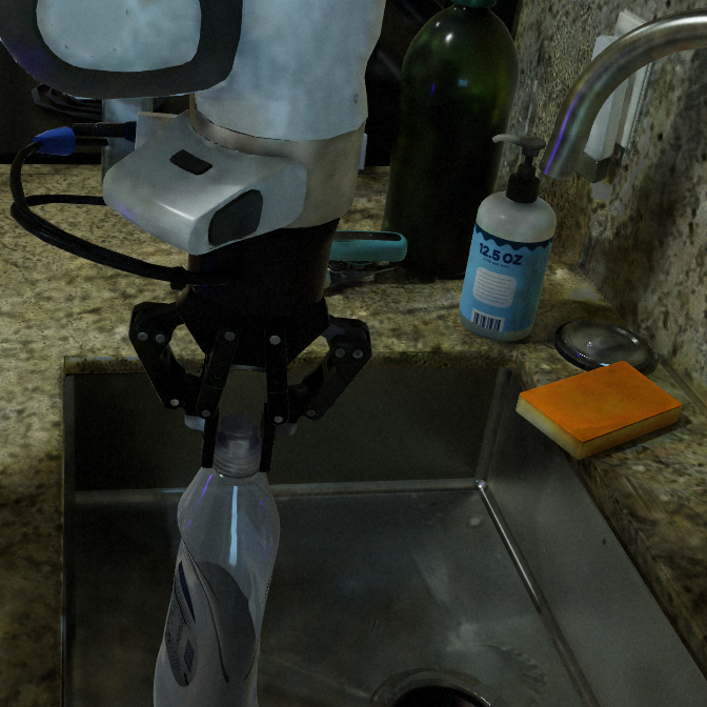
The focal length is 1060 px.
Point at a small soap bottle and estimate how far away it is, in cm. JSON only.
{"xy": [511, 307], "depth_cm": 92.5}
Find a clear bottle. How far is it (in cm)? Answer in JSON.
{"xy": [235, 521], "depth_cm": 62.1}
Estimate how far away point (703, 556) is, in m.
0.721
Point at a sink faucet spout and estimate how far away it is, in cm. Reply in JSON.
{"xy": [598, 86], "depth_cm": 68.0}
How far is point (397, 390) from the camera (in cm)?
94.6
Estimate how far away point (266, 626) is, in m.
0.849
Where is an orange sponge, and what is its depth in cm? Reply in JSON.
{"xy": [620, 397], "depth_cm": 85.0}
